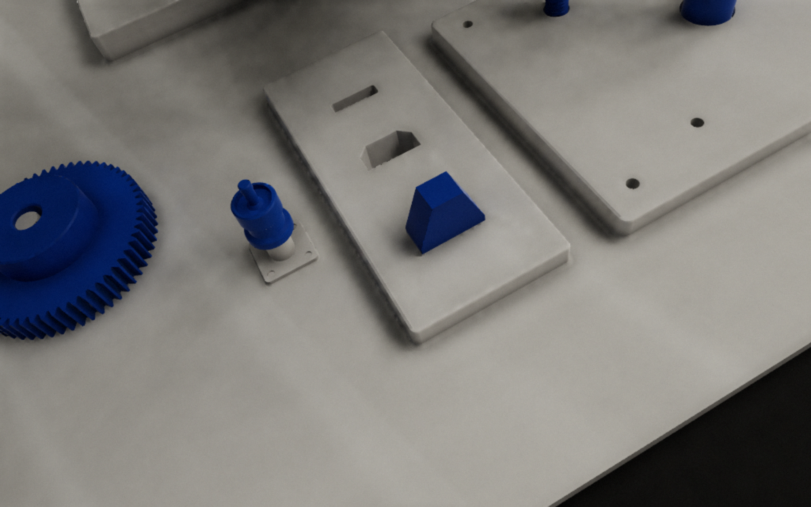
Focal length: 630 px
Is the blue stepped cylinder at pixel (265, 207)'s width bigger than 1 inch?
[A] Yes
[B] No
B
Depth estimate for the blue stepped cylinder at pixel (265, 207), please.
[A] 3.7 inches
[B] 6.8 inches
B
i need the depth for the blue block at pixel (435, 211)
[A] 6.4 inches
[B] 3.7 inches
A
